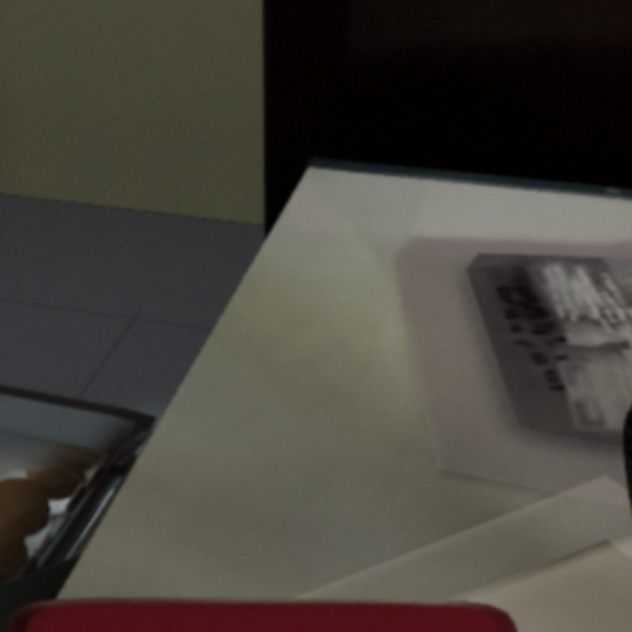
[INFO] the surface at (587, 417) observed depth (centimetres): 38.5
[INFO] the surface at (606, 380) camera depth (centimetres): 40.4
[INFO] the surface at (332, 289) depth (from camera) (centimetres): 47.0
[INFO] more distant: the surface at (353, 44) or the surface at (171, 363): surface at (171, 363)
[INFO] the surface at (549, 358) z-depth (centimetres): 41.7
